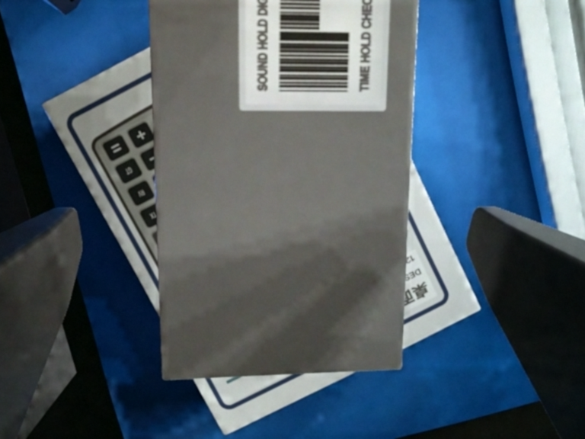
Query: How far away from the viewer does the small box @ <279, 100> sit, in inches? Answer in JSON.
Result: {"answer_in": 4.6}
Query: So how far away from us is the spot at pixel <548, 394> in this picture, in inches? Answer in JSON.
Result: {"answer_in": 3.7}
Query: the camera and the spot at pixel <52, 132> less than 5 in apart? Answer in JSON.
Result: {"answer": false}
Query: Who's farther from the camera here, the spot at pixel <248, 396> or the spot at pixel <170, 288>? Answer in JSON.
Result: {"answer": "spot at pixel <248, 396>"}
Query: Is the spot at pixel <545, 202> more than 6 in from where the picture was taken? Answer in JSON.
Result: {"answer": true}
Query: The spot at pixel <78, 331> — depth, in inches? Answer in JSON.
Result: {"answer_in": 10.6}
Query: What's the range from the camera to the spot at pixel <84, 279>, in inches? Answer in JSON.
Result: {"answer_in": 10.4}
